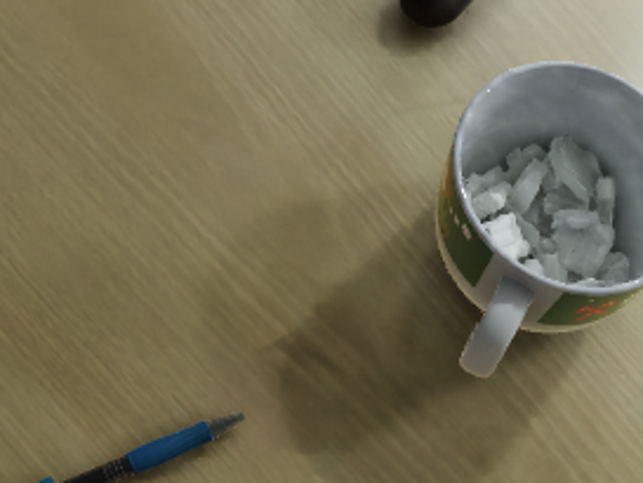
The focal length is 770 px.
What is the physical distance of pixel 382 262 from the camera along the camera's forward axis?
0.423m

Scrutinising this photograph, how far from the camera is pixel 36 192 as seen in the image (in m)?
0.433

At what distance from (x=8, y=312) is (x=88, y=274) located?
0.039 metres

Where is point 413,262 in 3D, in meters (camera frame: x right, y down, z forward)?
(0.052, 0.012, 0.423)

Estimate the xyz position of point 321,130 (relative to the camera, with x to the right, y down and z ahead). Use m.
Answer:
(0.005, -0.059, 0.455)

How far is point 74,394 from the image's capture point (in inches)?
15.36

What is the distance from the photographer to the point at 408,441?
0.382m

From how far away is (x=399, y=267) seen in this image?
1.383 feet

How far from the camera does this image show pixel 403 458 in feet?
1.240

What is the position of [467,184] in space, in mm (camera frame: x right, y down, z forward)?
(78, -29, 406)

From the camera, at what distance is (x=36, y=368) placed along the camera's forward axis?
0.395 m

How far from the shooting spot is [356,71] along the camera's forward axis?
18.58 inches

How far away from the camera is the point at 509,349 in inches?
15.87
